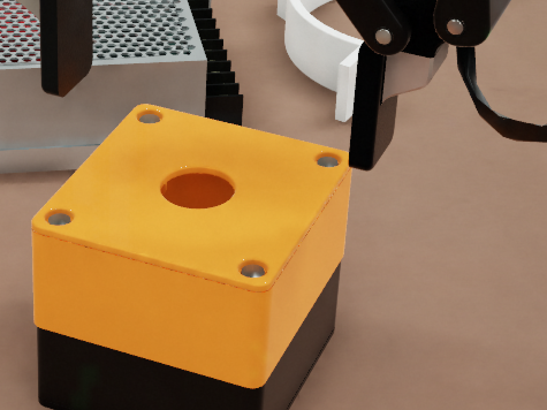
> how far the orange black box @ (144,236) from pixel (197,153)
1.9 inches
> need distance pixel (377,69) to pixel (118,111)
7.5 inches
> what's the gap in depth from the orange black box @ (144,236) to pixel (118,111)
5.6 inches
